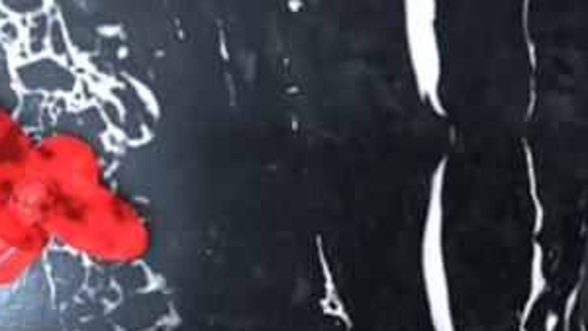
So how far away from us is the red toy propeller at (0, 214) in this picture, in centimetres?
27 centimeters.
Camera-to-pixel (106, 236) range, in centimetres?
27 centimeters.
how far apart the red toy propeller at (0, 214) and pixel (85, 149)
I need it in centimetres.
3 centimeters.
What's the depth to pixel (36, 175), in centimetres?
27 centimeters.
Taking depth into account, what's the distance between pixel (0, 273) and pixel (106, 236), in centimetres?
3 centimeters.
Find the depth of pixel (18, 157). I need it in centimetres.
27 centimeters.
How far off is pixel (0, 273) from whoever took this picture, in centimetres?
27 centimeters.
